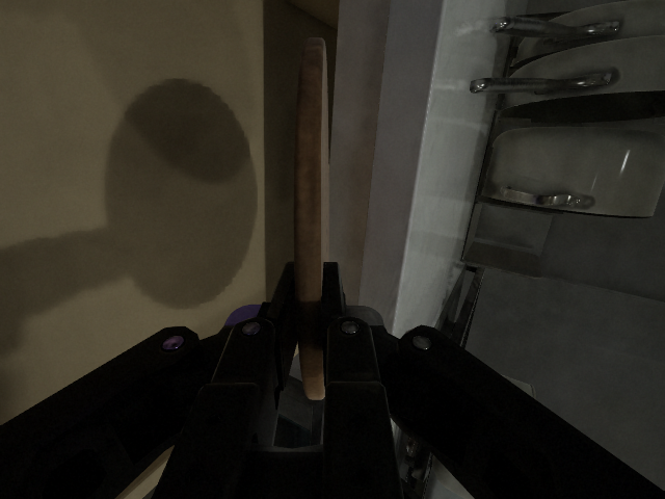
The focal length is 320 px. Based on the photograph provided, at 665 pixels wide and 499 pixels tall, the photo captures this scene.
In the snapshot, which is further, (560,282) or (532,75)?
(560,282)

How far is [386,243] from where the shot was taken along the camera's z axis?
0.263m

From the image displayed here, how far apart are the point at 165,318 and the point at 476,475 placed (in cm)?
28.6

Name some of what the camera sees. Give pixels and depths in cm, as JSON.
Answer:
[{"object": "round cork trivet", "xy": [311, 228], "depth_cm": 9.8}]

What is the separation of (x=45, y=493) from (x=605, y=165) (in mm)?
617

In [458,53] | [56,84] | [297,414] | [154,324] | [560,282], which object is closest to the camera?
[56,84]

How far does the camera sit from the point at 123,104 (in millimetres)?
222

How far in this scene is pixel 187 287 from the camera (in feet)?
1.001

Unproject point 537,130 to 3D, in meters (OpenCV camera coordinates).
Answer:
(0.322, -0.187, 0.508)

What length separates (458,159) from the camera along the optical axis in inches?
14.54

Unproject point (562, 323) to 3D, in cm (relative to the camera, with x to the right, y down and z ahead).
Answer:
(56.3, 18.2, 79.1)

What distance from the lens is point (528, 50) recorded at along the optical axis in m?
0.519

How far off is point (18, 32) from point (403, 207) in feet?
0.811

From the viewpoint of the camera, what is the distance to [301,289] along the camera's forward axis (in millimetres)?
101

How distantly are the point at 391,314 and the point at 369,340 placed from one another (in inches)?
8.01

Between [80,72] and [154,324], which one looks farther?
[154,324]

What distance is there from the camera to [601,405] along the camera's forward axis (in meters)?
0.799

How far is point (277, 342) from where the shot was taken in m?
0.089
